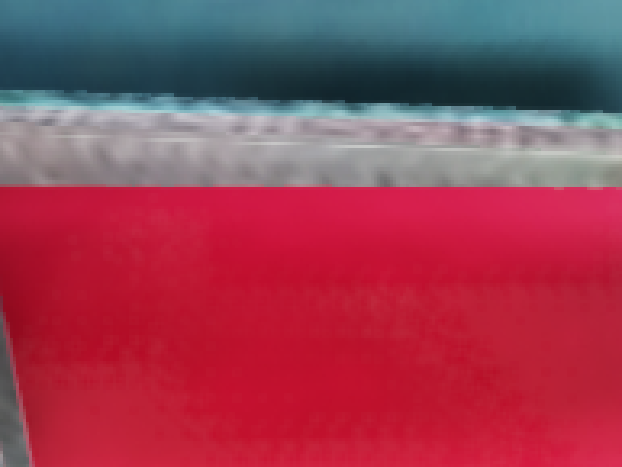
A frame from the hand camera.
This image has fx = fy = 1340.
Operator: Looking at this photo, what's the depth of the point at (159, 107)? Answer in a sentence.
Robot: The point at (159, 107) has a depth from the camera of 138 millimetres.
Operator: What's the distance between the point at (159, 107) and the point at (510, 349)? Answer in a sentence.
Robot: In the real scene, the point at (159, 107) and the point at (510, 349) are separated by 45 millimetres, point to point.
Operator: Estimate depth: the point at (475, 165). Answer in a sentence.
Robot: From the look of it, the point at (475, 165) is 131 millimetres from the camera.
Operator: Is the point at (369, 243) nearer to the point the photo was taken from than the point at (307, 27)?
Robot: Yes.
Operator: How far is it from the point at (369, 442) over to the point at (182, 259)? Reply in plain English.
Robot: Straight-line distance, the point at (369, 442) to the point at (182, 259): 30 millimetres.
Operator: Give the 3D distance separating the point at (369, 243) and the point at (307, 27). Answer in a sentence.
Robot: From the point at (369, 243) to the point at (307, 27) it is 36 millimetres.
Operator: How far from the camera would you say the point at (510, 349) is? Answer in a sentence.
Robot: The distance between the lens and the point at (510, 349) is 142 millimetres.
